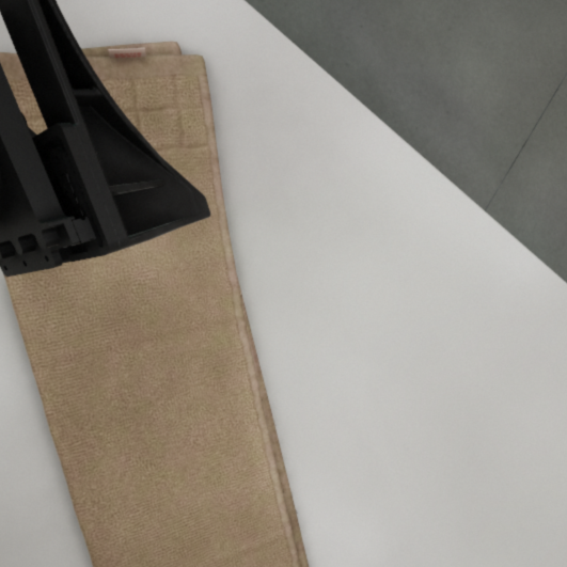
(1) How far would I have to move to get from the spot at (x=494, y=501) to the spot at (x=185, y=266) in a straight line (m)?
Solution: About 0.403 meters.
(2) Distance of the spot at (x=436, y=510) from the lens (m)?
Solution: About 0.405 meters.
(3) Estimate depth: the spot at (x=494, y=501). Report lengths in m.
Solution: About 0.425 meters.
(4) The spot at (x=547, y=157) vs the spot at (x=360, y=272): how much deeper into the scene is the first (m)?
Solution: About 1.052 meters.
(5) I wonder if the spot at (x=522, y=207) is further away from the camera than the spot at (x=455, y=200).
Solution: Yes.
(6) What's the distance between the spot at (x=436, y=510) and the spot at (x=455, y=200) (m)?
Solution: About 0.312 meters.
